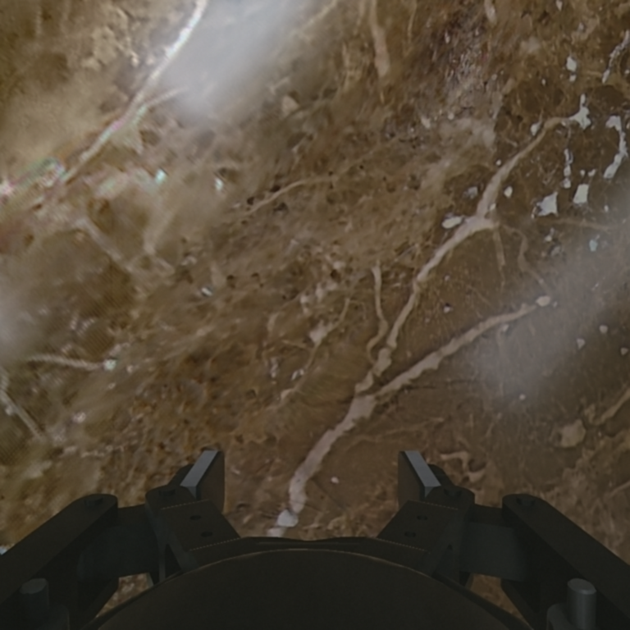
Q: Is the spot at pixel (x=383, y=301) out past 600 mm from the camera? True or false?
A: False
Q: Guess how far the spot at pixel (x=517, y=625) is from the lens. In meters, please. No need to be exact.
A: Around 0.09 m.
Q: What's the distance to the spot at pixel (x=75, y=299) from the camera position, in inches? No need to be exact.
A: Somewhere near 9 in.
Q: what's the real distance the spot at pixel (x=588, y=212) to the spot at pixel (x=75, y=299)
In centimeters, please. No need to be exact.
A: roughly 24 cm
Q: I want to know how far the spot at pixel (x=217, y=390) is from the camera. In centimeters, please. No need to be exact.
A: About 24 cm from the camera.
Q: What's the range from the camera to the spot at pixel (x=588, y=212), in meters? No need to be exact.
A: Close to 0.23 m.
